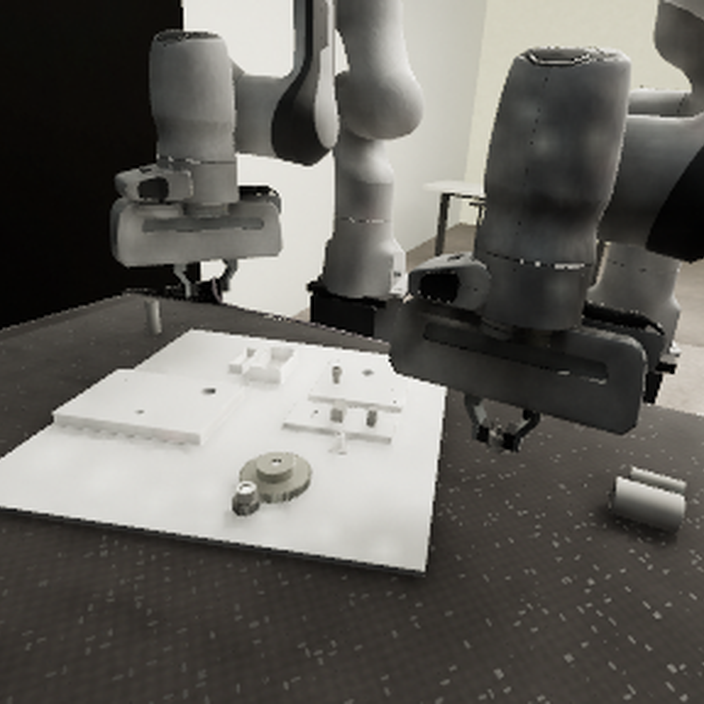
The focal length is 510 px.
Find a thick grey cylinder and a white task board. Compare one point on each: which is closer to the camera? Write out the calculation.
Thick grey cylinder: pixel (666, 507), depth ≈ 44.7 cm
White task board: pixel (128, 426), depth ≈ 49.7 cm
Depths: 44.7 < 49.7
Answer: thick grey cylinder
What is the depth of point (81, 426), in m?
0.502
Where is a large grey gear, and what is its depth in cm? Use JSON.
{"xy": [265, 475], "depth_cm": 43.9}
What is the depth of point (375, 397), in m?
0.605
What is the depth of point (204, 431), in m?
0.501
